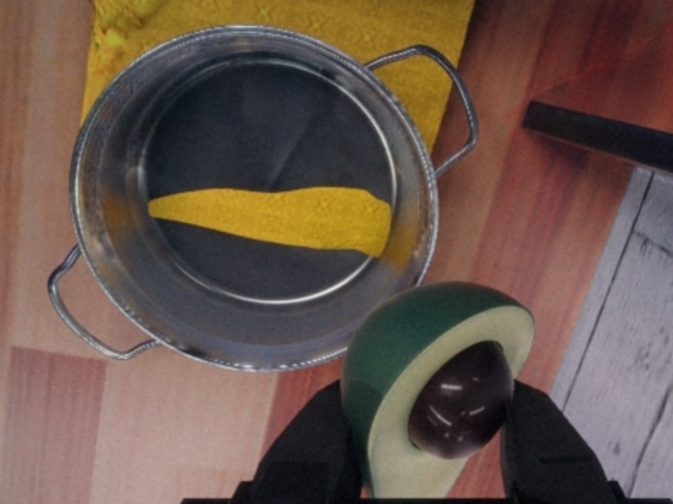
how much sideways and how much vertical for the gripper to target the silver metal pot seen at (208, 98)
(in centimeters) Round it. Just the number. Count right and down as positive. (-7, -8)
Find the depth of the silver metal pot seen at (208, 98). (in centimeters) Round it. Just the number. 19
